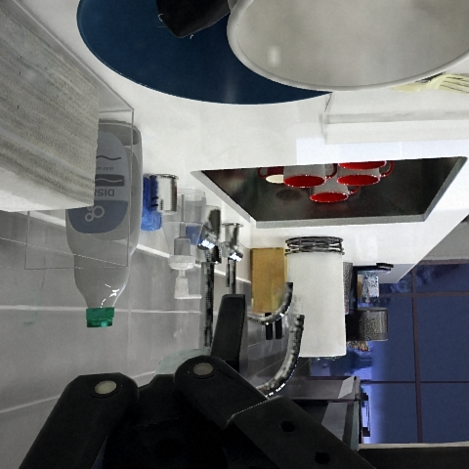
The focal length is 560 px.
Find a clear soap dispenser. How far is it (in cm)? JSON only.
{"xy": [183, 235], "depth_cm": 92.0}
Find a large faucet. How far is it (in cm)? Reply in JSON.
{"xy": [291, 355], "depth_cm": 116.0}
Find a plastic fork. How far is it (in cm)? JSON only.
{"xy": [403, 88], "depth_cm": 51.4}
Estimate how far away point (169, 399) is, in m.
0.115
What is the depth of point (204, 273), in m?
1.078
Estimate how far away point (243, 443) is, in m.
0.091
